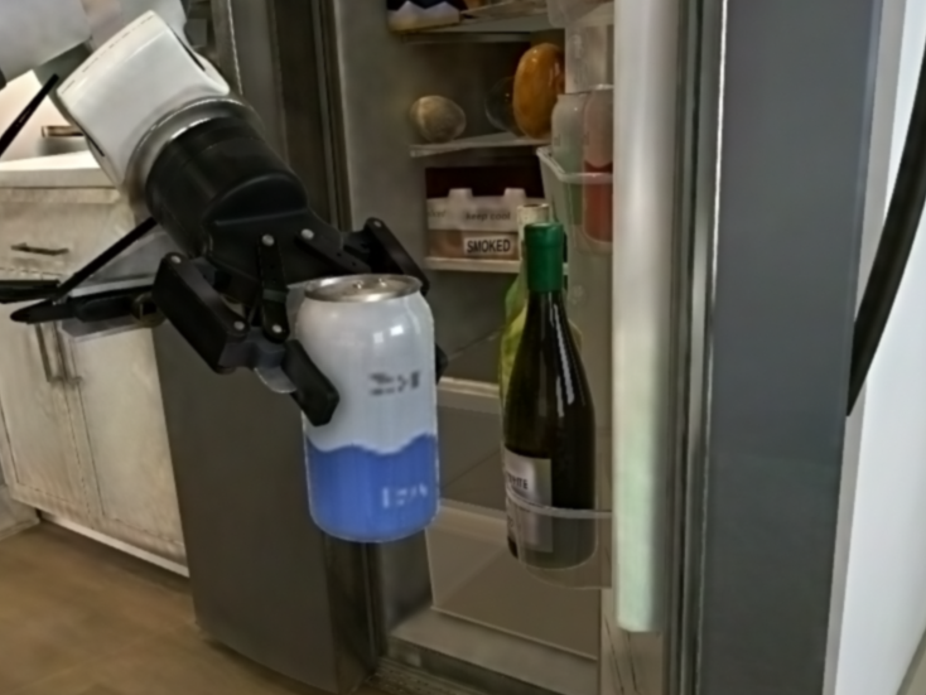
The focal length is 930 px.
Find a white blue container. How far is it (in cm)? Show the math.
Location: (372, 352)
Edge pixels: (362, 275), (373, 542)
Apparent size = √((373 − 362)² + (542 − 275)²) = 267 px
Real size ≈ 12.7 cm
Depth = focal length × real size ÷ apparent size = 930 × 12.7 ÷ 267 = 44.2 cm
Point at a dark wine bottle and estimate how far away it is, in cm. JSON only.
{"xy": [546, 382], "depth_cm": 77.3}
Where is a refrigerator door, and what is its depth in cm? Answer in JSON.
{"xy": [724, 559], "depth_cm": 70.5}
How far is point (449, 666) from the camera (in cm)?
157.5
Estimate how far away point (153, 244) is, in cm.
52.7
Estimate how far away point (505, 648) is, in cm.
156.0
